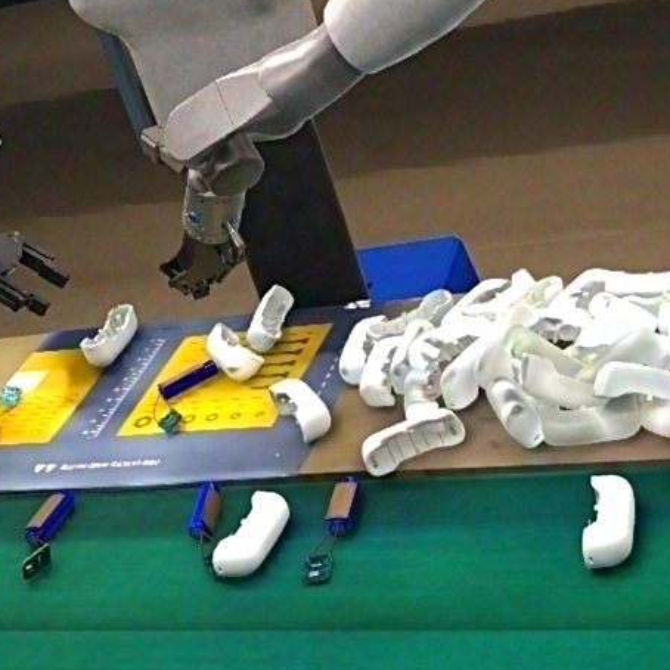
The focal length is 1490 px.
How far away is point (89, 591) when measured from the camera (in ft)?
4.50

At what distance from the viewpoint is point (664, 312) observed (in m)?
1.42

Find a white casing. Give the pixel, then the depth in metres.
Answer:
[297, 397], 1.483 metres

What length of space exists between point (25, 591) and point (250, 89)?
512 mm

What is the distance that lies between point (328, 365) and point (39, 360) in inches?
16.06

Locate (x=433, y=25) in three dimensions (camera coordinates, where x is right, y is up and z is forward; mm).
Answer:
(83, 262, 1260)

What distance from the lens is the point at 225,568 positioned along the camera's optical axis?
1.31m

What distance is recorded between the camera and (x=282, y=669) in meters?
1.20

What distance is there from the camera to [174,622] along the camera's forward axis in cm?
129.3

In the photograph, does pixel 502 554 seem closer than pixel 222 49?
Yes

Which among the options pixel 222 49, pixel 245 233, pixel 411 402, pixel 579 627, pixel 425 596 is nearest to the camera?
pixel 579 627

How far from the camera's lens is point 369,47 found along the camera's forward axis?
127.7 cm

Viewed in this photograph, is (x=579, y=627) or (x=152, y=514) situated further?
(x=152, y=514)

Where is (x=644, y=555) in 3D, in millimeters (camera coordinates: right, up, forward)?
(248, -177, 1188)

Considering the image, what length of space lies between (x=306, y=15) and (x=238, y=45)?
0.364 ft

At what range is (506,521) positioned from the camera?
4.191ft

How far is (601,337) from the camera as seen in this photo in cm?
138.0

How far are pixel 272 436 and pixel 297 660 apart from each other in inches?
13.11
